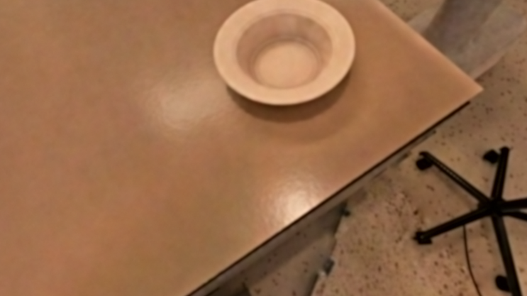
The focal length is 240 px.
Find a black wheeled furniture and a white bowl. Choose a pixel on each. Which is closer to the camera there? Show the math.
Black wheeled furniture: at (485, 204), depth ≈ 87.7 cm
White bowl: at (286, 62), depth ≈ 29.6 cm
Comparison: 29.6 < 87.7
Answer: white bowl
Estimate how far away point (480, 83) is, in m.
1.222
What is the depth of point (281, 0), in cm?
28.7
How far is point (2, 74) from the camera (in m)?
0.310
